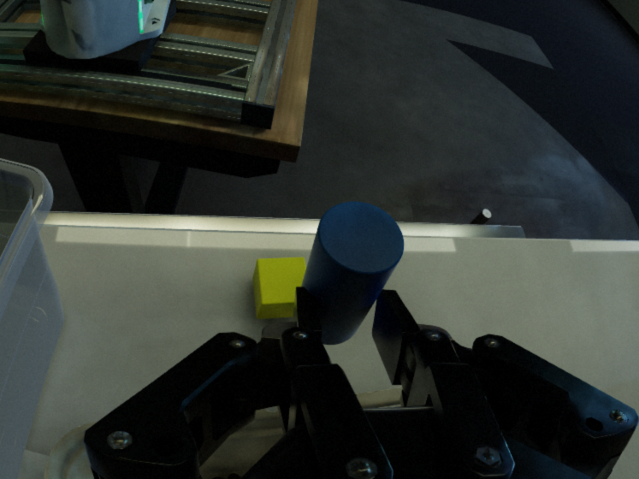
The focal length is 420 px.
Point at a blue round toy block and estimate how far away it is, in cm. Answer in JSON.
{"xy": [341, 274], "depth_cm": 13.4}
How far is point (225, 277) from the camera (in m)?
0.261
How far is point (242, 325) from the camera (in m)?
0.247
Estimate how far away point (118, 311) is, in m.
0.239
